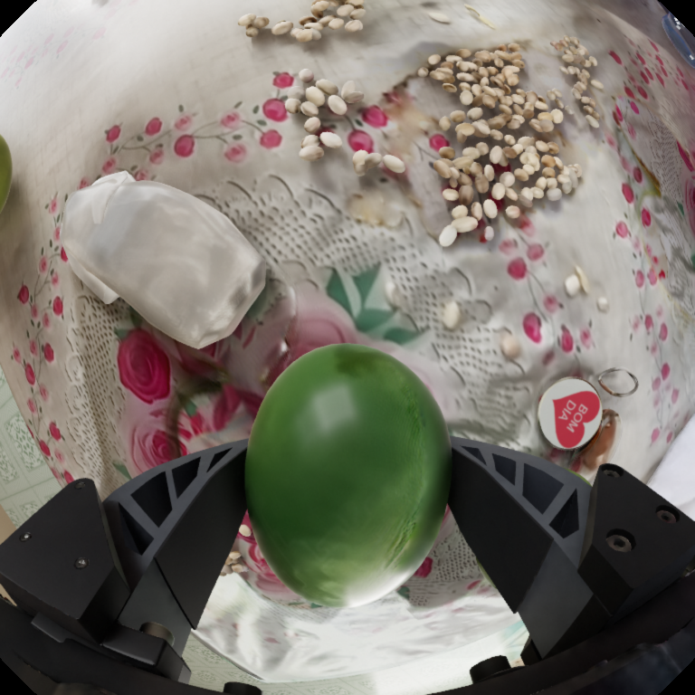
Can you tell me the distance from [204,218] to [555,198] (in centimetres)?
15.8

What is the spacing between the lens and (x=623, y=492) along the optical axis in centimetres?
4.3

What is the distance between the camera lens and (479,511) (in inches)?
2.80

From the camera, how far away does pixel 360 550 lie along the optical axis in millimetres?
64

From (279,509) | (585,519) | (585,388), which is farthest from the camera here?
(585,388)

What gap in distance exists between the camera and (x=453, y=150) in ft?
0.38

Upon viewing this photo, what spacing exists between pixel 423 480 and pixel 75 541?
2.84 inches

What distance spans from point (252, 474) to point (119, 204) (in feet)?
0.39

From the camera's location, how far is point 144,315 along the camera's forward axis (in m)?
0.11

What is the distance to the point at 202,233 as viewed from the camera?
0.348 feet

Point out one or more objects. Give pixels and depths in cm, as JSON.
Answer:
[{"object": "white wrapped packet", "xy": [141, 227], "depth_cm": 10.0}, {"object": "round keychain", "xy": [566, 418], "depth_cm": 13.6}]

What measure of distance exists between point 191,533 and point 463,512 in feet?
0.23

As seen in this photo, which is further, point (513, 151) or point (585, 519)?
point (513, 151)

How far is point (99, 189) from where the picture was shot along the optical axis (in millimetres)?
102

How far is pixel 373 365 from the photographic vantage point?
3.17 inches

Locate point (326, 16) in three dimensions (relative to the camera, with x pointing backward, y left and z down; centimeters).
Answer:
(-9.8, 1.1, -16.4)

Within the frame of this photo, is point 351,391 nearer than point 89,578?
No

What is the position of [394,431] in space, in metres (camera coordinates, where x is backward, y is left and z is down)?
(-0.070, -0.010, 0.019)
